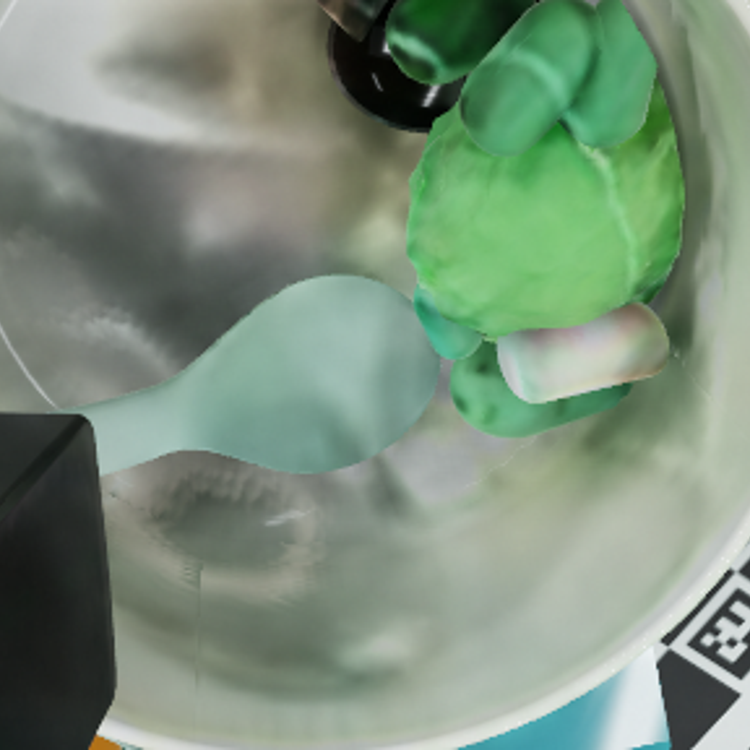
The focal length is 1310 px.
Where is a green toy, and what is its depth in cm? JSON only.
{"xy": [569, 152], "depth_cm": 17.6}
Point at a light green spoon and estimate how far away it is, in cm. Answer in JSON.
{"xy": [298, 410], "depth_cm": 21.1}
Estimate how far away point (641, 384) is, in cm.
21.4
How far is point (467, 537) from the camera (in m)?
0.220
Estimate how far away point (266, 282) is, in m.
0.212
